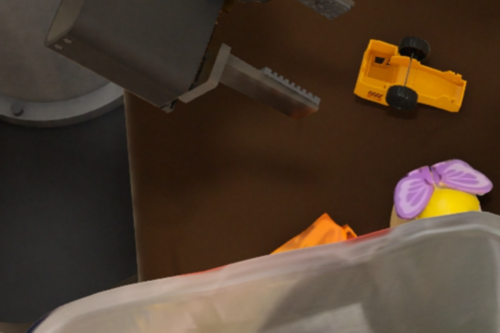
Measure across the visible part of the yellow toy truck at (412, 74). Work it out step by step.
Actual span ~ 6.9 cm
Edges: (362, 61), (464, 88)
Apparent span = sqrt((464 - 362)**2 + (88 - 61)**2) = 106 px
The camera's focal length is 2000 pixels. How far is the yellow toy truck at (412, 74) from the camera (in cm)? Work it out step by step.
Distance = focal length * actual span / apparent span = 2000 * 6.9 / 106 = 130.2 cm
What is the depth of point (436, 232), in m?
1.036
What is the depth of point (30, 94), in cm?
167.9
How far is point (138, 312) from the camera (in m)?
1.047
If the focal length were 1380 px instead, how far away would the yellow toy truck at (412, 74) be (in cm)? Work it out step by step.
Distance = focal length * actual span / apparent span = 1380 * 6.9 / 106 = 89.8 cm
